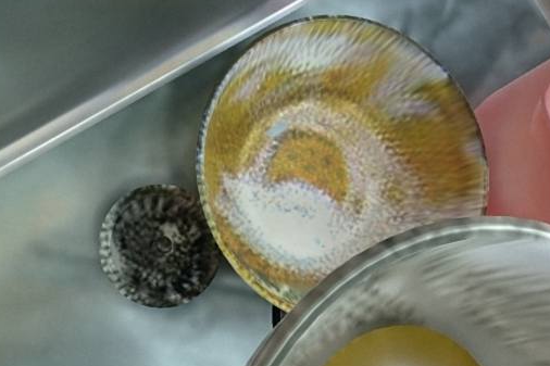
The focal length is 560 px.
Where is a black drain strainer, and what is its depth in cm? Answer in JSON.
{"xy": [159, 229], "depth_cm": 33.1}
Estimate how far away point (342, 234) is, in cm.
35.8
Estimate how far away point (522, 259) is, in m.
0.117
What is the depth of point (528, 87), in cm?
31.6
